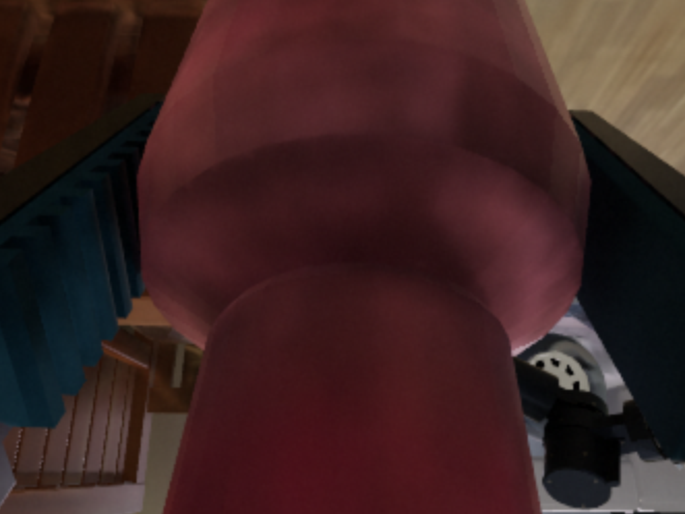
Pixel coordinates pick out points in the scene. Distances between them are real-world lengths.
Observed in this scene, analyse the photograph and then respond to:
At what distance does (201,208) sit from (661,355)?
4.1 centimetres

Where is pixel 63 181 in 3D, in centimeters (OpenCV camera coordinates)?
(-2.6, -0.7, 5.6)

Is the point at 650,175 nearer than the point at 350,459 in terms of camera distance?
No

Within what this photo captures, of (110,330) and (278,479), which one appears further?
(110,330)

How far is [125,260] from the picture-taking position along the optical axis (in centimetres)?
6.5

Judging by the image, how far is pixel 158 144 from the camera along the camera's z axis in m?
0.057

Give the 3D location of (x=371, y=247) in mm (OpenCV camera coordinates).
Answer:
(2, -1, 48)

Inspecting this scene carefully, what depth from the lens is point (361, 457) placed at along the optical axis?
0.118 feet

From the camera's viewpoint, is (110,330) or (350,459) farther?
(110,330)

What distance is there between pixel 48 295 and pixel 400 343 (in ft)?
0.095

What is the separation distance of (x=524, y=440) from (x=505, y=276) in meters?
0.014

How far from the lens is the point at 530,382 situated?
2.096 feet

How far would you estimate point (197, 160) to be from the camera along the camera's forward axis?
5.0 centimetres

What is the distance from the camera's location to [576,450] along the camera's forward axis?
586 millimetres

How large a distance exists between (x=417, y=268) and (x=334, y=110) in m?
0.015

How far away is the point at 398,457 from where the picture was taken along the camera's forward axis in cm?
3.6

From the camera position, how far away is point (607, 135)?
7.2 centimetres

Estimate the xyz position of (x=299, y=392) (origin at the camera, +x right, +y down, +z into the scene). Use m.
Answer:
(-0.003, 0.009, 0.040)

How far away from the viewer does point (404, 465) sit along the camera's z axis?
36 millimetres

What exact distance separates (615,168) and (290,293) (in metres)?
0.040
